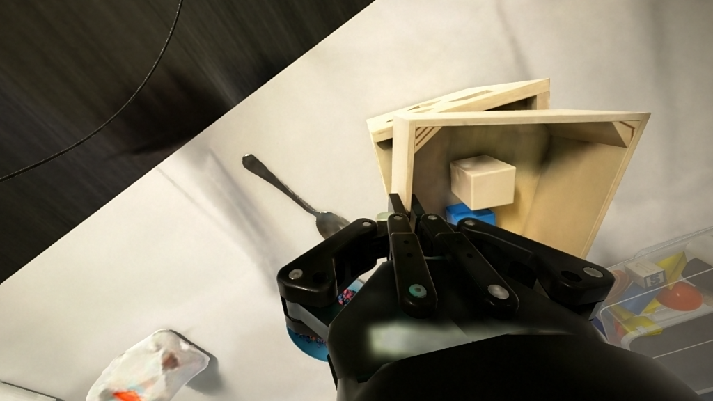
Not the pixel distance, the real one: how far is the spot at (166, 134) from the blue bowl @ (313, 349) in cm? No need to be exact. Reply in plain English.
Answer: approx 159 centimetres
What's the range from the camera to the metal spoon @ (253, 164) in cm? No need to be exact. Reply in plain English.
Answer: 34 centimetres, roughly.
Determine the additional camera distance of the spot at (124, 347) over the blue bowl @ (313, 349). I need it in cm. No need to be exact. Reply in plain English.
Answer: I'd say 11 centimetres.
